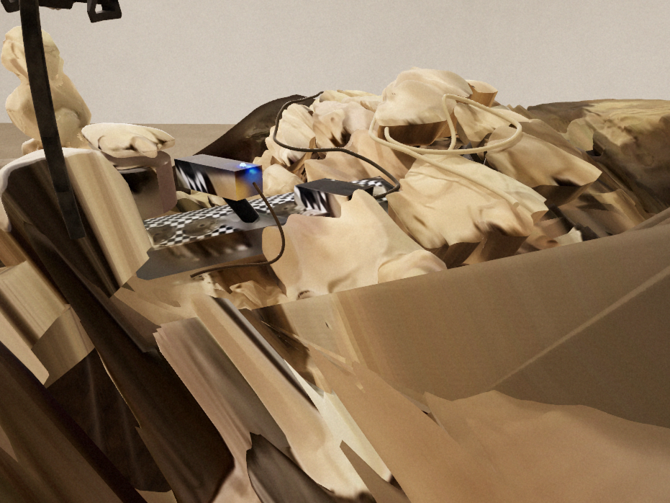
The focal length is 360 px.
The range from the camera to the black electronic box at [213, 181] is 33 cm.
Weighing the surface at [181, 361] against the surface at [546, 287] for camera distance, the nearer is the surface at [546, 287].
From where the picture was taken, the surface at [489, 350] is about 23 cm away.
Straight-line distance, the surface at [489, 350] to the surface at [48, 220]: 32 cm.
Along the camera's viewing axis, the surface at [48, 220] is 26 cm out.
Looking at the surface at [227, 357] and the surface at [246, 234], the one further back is the surface at [246, 234].
